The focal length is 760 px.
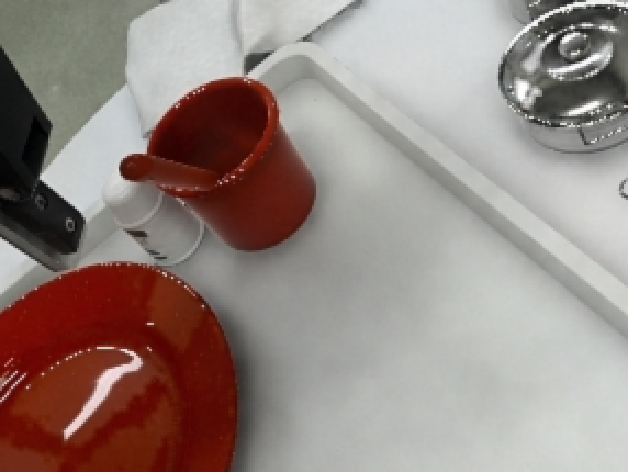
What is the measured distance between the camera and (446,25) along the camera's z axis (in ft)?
1.854

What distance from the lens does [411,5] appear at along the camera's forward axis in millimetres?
593

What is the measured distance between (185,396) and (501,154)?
0.816 ft

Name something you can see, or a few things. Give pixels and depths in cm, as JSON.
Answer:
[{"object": "red mug", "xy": [233, 126], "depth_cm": 52.3}, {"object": "red utensil", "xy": [165, 174], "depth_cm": 38.8}]

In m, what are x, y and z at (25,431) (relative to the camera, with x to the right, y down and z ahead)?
(-0.189, 0.129, 0.514)

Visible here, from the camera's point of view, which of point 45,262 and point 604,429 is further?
point 604,429

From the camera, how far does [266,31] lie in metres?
0.605

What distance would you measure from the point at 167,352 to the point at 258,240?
91mm

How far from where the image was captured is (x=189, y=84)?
61.2 cm

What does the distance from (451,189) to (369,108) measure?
85 mm

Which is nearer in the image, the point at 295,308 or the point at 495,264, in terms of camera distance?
the point at 495,264

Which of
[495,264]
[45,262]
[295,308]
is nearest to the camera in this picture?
[45,262]

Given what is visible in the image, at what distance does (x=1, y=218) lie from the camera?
0.782 feet

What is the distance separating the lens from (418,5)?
59.0 cm

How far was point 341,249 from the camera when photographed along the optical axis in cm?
48.7

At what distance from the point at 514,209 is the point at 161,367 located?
0.796ft

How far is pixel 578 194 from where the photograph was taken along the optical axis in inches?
17.46

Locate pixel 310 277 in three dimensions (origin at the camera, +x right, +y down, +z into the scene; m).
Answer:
(-0.001, 0.027, 0.485)
